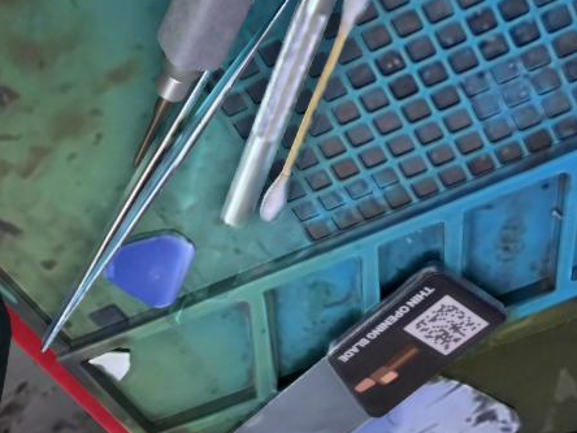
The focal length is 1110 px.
Q1. What depth does the camera see the metal pry blade at pixel (x=428, y=307) at (millimeters)?
A1. 311

Q2. Give me the depth of the blue pry pick at pixel (x=148, y=271). Answer in millimeters.
A2. 309

Q3. Check: the grey precision screwdriver at pixel (x=191, y=34) nearer than 300 mm to camera?
A3. yes

Q4. What's the depth of the steel tweezers at pixel (x=118, y=225) in this frame (millimeters)?
A4. 286

Q5. distance camera the point at (x=12, y=30)
Answer in millimeters.
A5. 258

Q6. how far away is the point at (x=503, y=86) from the camera in this shot
Answer in millimeters.
A6. 275

Q7. At what distance from the camera does the point at (x=368, y=26) appear (millimeters)?
A7. 262

